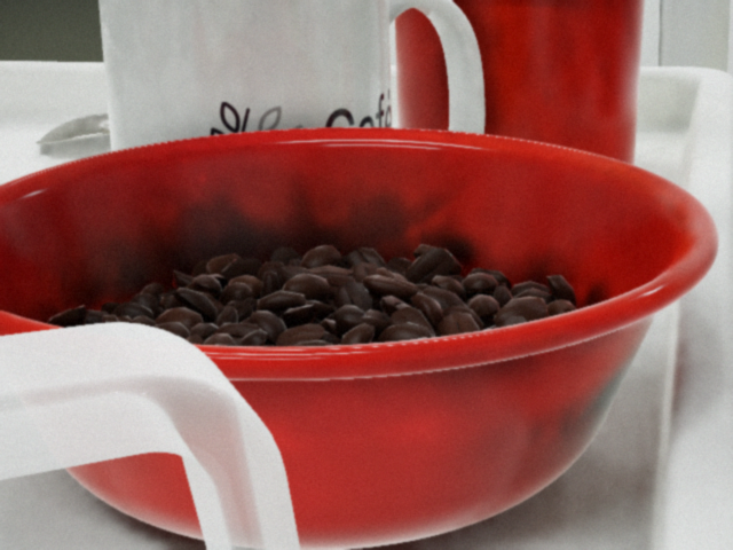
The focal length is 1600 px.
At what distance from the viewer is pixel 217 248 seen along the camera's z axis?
0.40 metres

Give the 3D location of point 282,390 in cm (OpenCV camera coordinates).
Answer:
(-1.4, 1.9, 26.9)

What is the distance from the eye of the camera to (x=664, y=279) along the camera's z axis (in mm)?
289

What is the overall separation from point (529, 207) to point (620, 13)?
145 millimetres

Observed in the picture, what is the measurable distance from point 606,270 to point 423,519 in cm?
9.2

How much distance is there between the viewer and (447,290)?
365 mm

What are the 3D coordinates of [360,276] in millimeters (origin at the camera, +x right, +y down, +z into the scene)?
(-1, 0, 379)

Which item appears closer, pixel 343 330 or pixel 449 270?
pixel 343 330

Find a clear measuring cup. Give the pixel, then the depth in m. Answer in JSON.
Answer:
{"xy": [63, 371], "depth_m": 0.169}

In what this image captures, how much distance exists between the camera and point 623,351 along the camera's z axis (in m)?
0.30

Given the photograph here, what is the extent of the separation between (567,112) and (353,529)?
246 mm

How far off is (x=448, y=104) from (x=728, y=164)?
90 millimetres

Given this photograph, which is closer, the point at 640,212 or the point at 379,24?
the point at 640,212

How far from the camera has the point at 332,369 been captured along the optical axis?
25.8 cm

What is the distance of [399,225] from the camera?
0.40m

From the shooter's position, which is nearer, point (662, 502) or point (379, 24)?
point (662, 502)

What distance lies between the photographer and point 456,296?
0.36 meters

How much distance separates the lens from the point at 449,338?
0.26 meters
